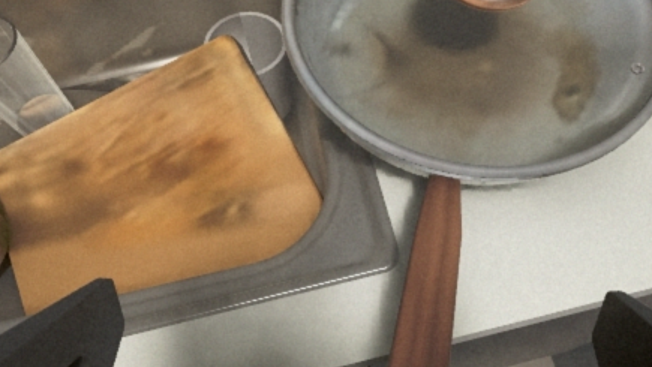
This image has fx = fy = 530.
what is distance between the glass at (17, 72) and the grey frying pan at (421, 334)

approx. 42.6cm

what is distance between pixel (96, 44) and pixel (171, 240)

approx. 26.1cm

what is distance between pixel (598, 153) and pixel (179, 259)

approx. 31.9cm

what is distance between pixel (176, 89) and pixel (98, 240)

approx. 14.8cm

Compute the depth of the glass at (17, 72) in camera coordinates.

approx. 47.6cm

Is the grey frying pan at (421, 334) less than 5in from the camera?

no

